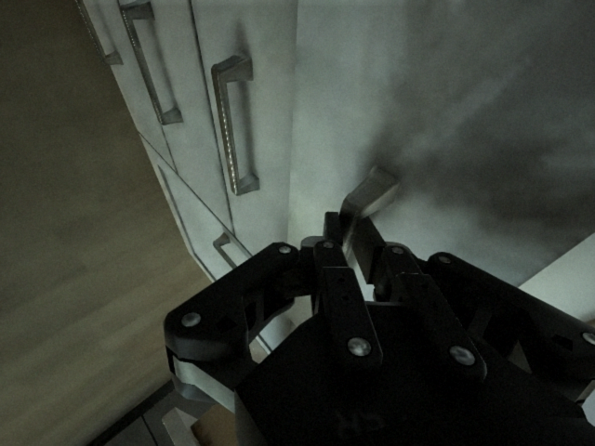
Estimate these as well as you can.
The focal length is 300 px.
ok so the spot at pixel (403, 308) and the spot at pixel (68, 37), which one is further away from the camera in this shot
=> spot at pixel (68, 37)
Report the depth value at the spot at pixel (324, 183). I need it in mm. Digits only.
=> 206
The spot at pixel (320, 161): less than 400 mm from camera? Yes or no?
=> Yes
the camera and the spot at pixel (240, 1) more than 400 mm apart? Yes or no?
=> No
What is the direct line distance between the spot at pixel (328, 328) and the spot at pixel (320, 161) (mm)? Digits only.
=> 135
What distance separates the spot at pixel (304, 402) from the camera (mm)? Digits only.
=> 66
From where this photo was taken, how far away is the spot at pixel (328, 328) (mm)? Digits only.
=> 83
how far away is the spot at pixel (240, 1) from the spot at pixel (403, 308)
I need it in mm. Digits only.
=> 234
